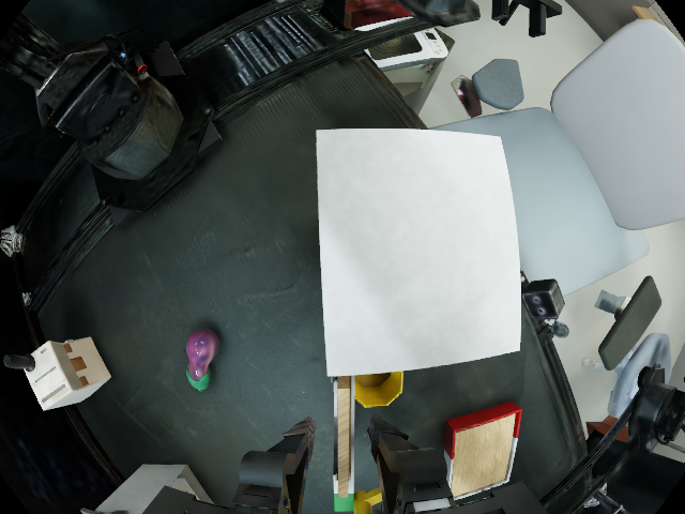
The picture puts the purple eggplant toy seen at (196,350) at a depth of 26.6 cm.
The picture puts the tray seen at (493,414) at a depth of 28.2 cm.
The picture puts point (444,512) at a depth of 6.7 cm.
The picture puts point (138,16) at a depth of 23.5 cm.
